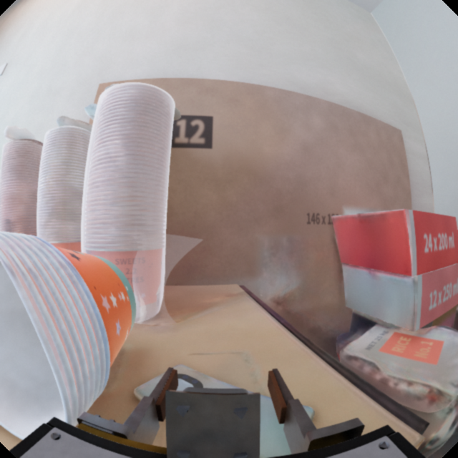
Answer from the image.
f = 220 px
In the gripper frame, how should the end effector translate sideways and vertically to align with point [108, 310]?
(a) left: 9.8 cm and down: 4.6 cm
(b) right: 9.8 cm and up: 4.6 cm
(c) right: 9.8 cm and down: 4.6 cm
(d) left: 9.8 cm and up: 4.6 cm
(d) left: 9.8 cm and up: 4.6 cm

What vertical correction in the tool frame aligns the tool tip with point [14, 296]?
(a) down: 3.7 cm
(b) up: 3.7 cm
(b) up: 3.7 cm

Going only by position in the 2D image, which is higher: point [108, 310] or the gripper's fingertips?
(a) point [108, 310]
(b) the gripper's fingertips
(a) point [108, 310]

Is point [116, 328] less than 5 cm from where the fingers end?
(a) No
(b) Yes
(a) No

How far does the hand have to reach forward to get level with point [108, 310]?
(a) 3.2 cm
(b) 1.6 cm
(b) 1.6 cm

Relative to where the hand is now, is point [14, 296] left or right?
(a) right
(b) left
(b) left

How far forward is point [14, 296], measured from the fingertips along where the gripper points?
1.2 cm

